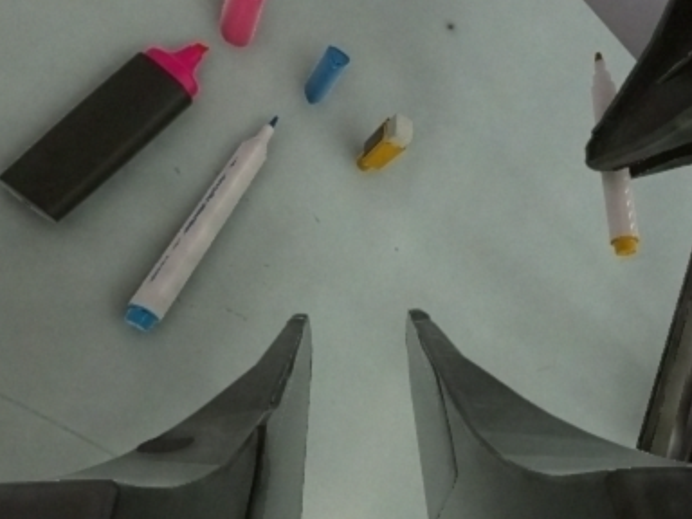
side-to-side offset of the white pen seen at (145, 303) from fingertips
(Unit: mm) 78 millimeters left.
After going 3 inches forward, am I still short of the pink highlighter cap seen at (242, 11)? Yes.
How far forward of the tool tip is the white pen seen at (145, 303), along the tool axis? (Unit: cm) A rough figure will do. 2 centimeters.
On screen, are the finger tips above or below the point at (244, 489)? Above.
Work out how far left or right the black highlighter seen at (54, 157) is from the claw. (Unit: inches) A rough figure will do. 4 inches left.
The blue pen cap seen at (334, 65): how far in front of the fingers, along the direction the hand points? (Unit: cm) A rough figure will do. 13 centimeters.
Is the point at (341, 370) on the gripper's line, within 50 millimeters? No.
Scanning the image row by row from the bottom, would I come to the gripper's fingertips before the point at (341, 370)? No.
